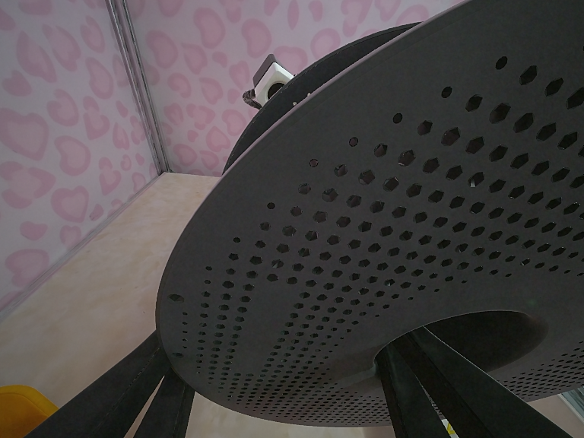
1. Report the depth value at the point at (183, 341).
6.2 cm
2. Q: distance between the point at (547, 288) and the point at (141, 180)?
73.9 cm
3. Distance, the point at (183, 341) to the point at (36, 323)?
39.6 cm
4. I'd like the distance from the camera to the point at (141, 180).
59.3 cm
5. Range to the point at (424, 10)?
48.2 cm
6. Depth to the point at (547, 288), please.
5.5 cm
7. Estimate how far from the lens the point at (446, 311) is.
5.9 cm
